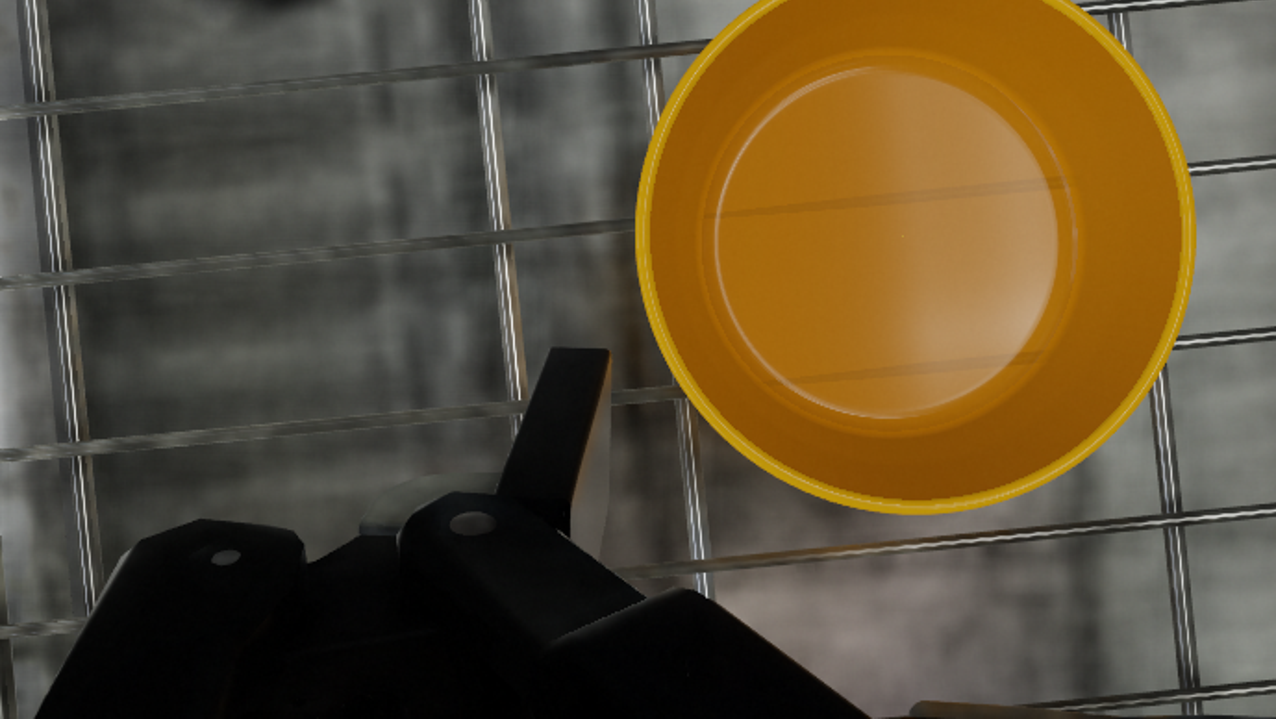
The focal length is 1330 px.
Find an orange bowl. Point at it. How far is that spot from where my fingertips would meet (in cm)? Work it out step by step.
Where the fingertips would meet: pixel (952, 390), depth ≈ 16.8 cm
Orange bowl: pixel (976, 290), depth ≈ 20.3 cm
Forward = object depth - fingertip depth = 20.3 - 16.8 = 3.5 cm
Right of the fingertips ≈ 1.0 cm
Down from the fingertips ≈ -1.2 cm
Straight-line distance = √(forward² + right² + down²) = √(3.5² + 1.0² + (-1.2)²) = 3.8 cm
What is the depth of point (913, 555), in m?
0.232
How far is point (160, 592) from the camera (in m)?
0.099
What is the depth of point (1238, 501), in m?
0.232
